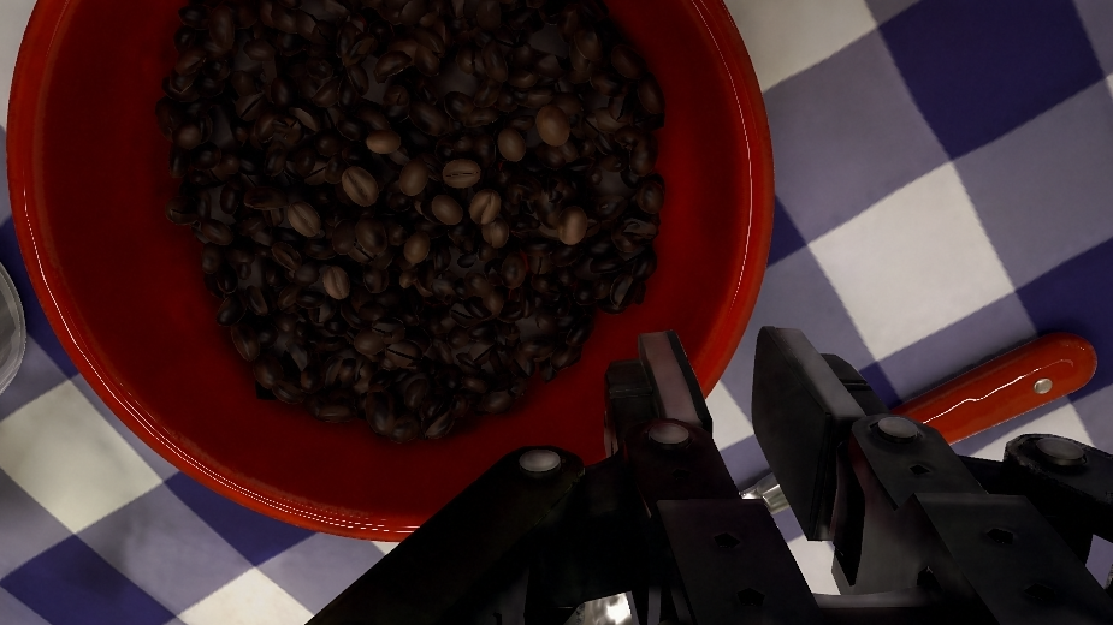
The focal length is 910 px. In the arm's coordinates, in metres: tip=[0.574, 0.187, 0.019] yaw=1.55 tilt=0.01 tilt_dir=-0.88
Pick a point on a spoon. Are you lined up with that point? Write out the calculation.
Spoon: pixel (1058, 375)
Going straight down, the gripper lands at: (668, 266)
Error right in the picture: about 0.112 m
Error up in the picture: about -0.041 m
Picture right, in the arm's axes = (cos(yaw), sin(yaw)) = (cos(1.55), sin(1.55)) = (0.021, 1.000)
Picture up, in the arm's axes = (-sin(yaw), cos(yaw)) = (-1.000, 0.021)
Move = error right * picture right + error up * picture up = 0.112 * (0.021, 1.000) + (-0.041) * (-1.000, 0.021) = (0.043, 0.111) m
Goal = tip + move = (0.574, 0.187) + (0.043, 0.111) = (0.617, 0.298) m
Length of the move = sqrt(0.043^2 + 0.111^2) = 0.119 m
Lined up (within 0.02 m)? 0.119 >= 0.02, so no
